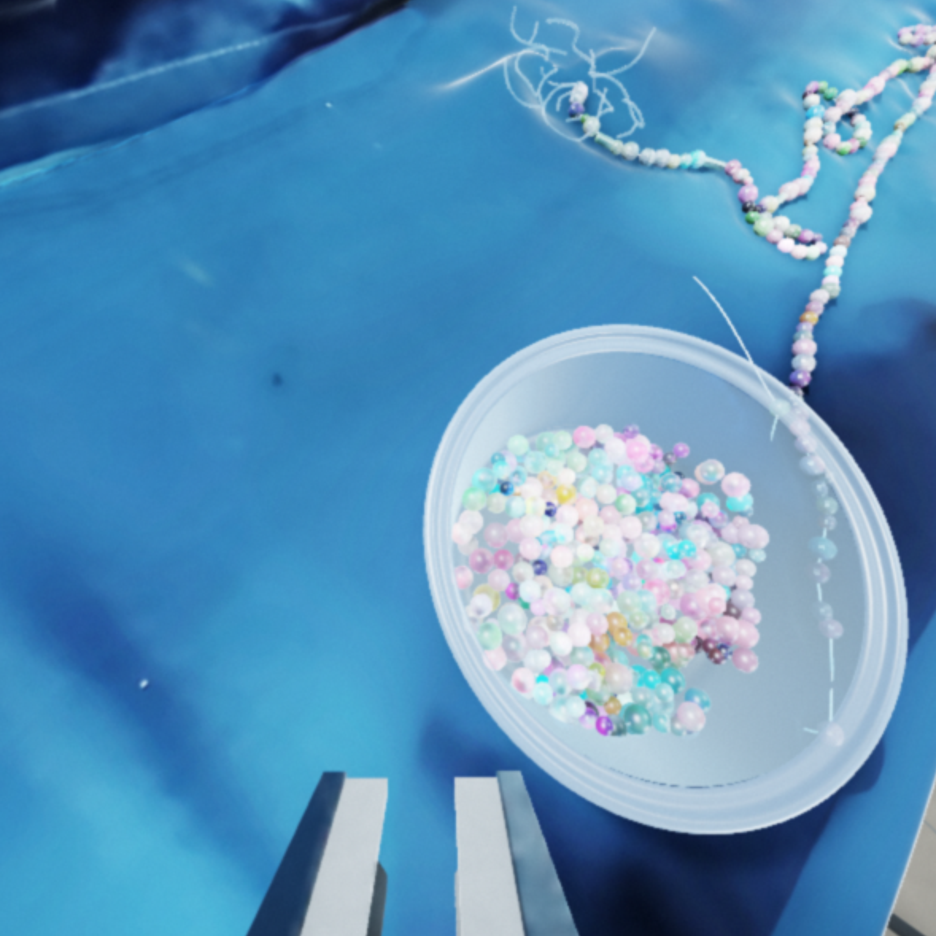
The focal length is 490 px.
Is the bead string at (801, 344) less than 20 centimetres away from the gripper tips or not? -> no
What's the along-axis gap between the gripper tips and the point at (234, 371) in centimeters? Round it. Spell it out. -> thirteen centimetres
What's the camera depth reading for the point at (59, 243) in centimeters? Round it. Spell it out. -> twenty-four centimetres
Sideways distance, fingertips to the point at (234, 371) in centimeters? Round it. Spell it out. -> left nine centimetres
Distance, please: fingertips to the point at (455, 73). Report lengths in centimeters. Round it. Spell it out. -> thirty-nine centimetres
